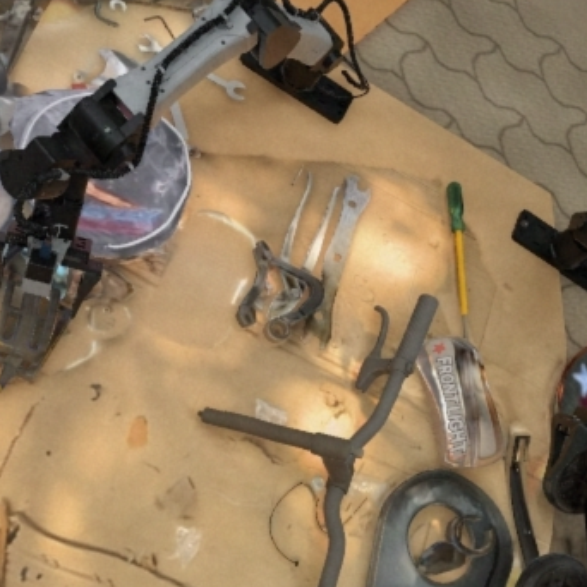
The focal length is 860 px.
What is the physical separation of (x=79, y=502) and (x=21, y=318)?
0.247 meters

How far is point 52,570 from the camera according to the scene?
1.030 meters

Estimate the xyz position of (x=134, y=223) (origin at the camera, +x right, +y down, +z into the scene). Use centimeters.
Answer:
(-22.3, -9.6, 121.1)

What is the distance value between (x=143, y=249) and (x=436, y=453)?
534mm

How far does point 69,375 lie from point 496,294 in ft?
2.400

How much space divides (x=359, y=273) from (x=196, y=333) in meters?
0.299

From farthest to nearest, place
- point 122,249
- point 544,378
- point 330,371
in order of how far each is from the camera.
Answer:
point 544,378, point 330,371, point 122,249

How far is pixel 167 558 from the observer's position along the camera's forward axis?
3.567 ft

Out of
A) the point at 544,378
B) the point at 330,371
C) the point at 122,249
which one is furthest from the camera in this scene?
the point at 544,378

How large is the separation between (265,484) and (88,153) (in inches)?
19.64

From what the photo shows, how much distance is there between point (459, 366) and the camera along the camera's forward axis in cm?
133.5

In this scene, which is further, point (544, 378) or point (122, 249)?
point (544, 378)

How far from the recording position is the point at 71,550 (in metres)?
1.048

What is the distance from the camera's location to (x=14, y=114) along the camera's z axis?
47.54 inches

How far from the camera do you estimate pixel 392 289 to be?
139.2 cm

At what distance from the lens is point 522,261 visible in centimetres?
152.0

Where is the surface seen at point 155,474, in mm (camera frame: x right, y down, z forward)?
(-184, 242, 1126)

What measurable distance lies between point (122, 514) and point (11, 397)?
0.209 meters

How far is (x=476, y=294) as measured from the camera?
145.3 centimetres

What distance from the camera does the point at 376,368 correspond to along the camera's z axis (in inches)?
49.83

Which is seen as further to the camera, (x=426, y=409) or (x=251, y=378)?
(x=426, y=409)

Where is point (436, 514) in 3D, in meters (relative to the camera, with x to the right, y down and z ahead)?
(0.213, 0.328, 1.260)

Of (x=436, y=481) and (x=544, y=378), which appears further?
(x=544, y=378)
